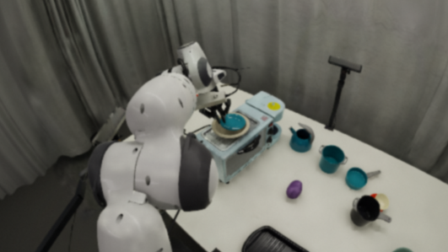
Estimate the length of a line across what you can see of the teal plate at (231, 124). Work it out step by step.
True span ≈ 10.3 cm
Edges: (220, 122), (245, 122)
Apparent span = 245 - 220 = 25 px
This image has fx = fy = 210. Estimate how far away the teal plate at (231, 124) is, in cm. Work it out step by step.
Depth = focal length × true span / apparent span = 210 × 10.3 / 25 = 86.5 cm
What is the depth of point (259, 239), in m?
0.664
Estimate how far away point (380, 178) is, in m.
0.708
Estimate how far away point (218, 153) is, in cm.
79.6
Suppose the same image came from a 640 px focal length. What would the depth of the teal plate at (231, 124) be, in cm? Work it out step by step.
Depth = focal length × true span / apparent span = 640 × 10.3 / 25 = 263.7 cm
